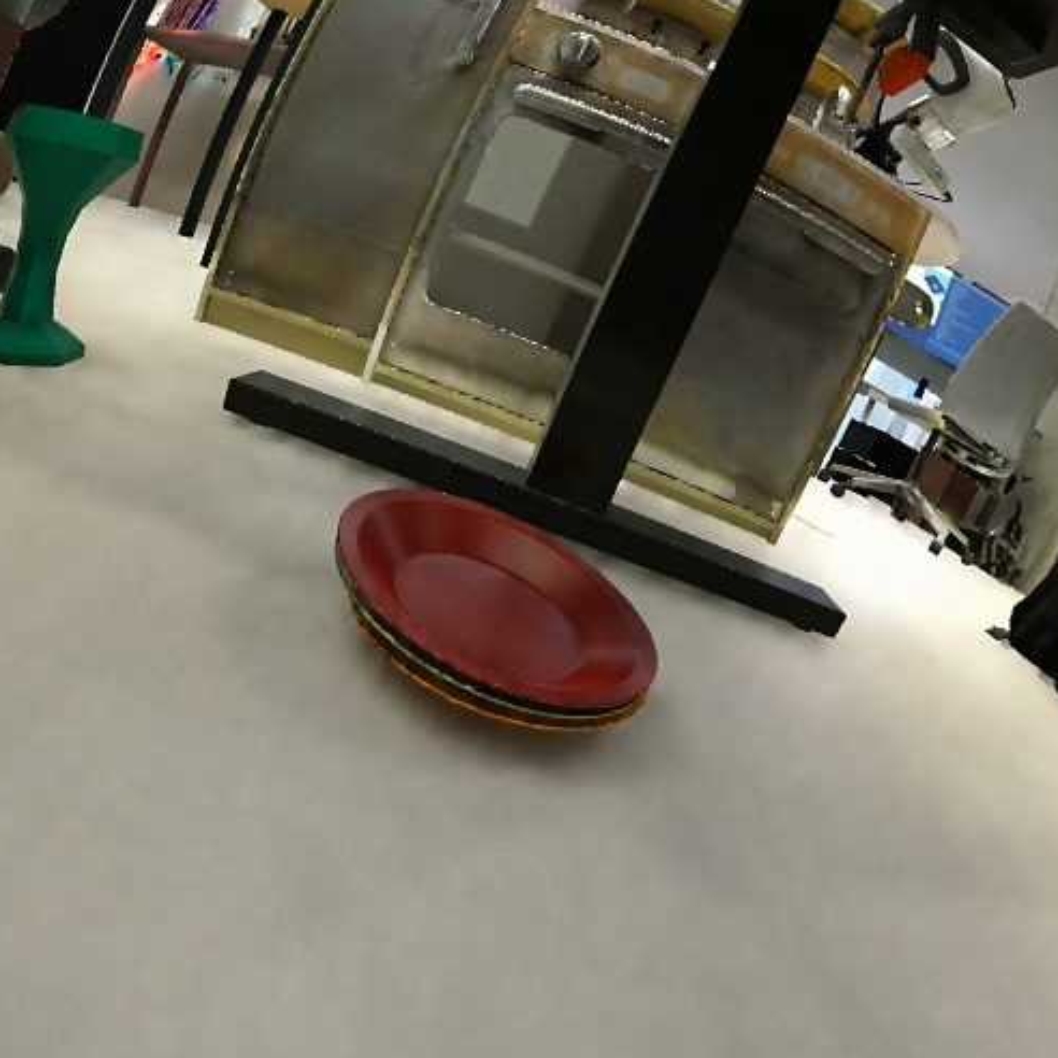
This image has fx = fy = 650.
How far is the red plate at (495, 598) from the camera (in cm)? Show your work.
True size: about 16.9 cm
Opposite edges: (339, 521), (653, 678)
Size in the image = sqrt((653 - 339)^2 + (678 - 521)^2) = 351 px
Distance from the camera = focal length * true size / size in the image = 650 * 16.9 / 351 = 31.3 cm
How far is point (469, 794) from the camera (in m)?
0.238
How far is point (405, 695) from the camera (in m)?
0.277
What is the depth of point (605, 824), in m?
0.254
